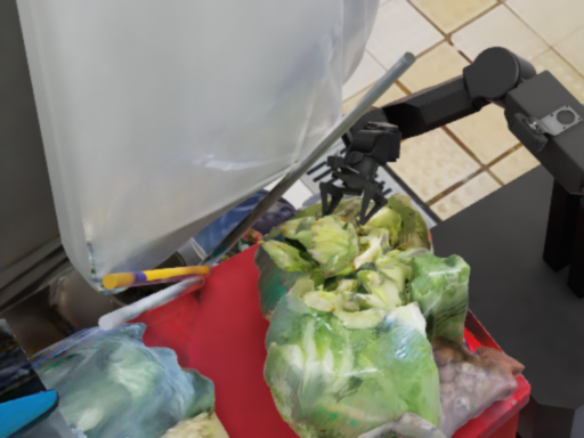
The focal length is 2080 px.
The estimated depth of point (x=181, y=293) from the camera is 4.45m.
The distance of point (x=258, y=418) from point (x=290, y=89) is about 0.73m.
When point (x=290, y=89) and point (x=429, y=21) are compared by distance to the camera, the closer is point (x=290, y=89).
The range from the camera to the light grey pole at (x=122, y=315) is 3.94m.
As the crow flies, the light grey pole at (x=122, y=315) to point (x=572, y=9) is 2.35m.
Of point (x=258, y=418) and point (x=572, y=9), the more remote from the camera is point (x=572, y=9).
